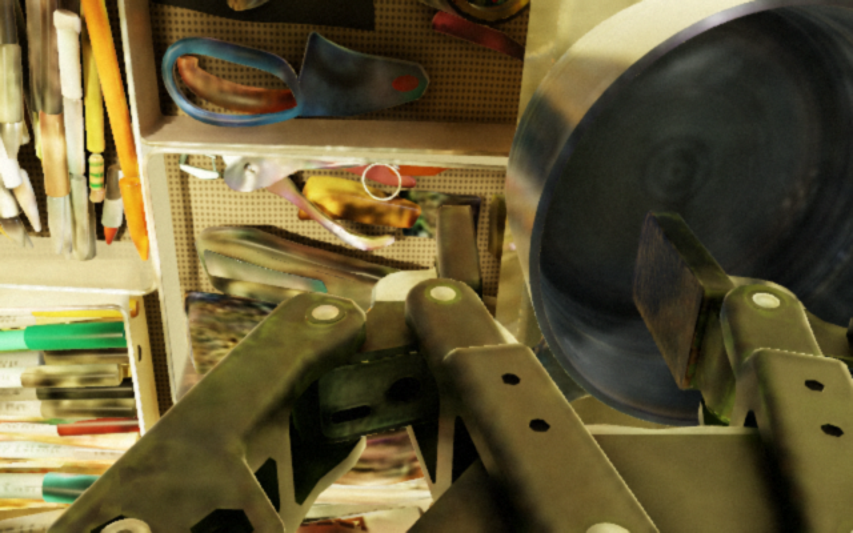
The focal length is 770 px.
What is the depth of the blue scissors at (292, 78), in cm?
37.2
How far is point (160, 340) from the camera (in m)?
0.449
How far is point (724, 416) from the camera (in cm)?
13.1
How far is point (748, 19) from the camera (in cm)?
20.0
